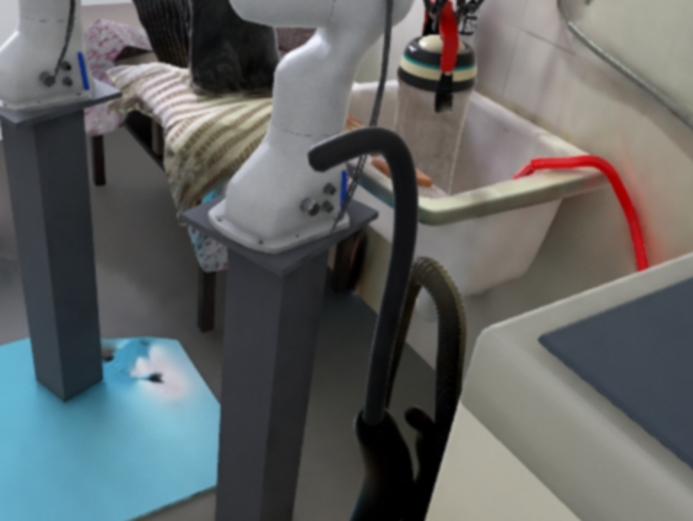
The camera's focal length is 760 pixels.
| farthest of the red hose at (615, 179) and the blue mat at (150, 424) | blue mat |
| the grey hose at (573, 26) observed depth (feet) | 4.6 |
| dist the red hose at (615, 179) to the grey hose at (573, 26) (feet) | 1.0 |
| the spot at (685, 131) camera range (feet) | 4.3 |
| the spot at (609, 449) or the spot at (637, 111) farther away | spot at (637, 111) |
